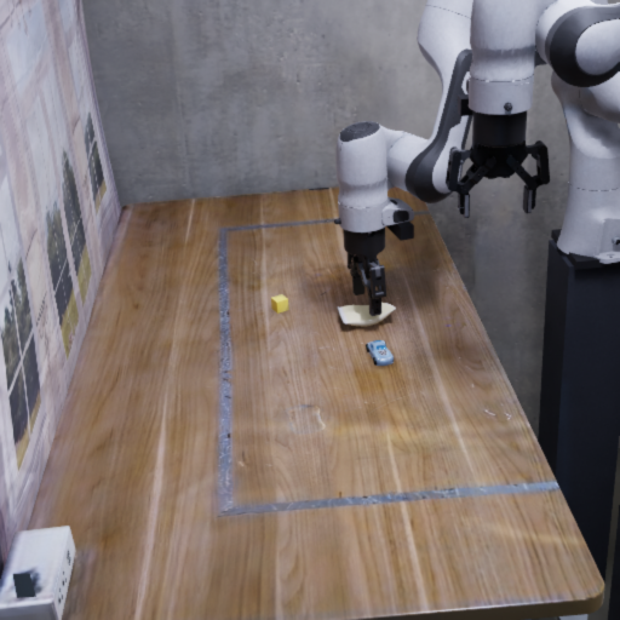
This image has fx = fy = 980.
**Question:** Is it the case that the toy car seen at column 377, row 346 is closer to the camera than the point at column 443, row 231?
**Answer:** Yes.

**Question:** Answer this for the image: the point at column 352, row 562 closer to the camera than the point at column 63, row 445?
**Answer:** Yes.

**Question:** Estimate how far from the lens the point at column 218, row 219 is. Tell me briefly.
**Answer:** 2.33 metres.

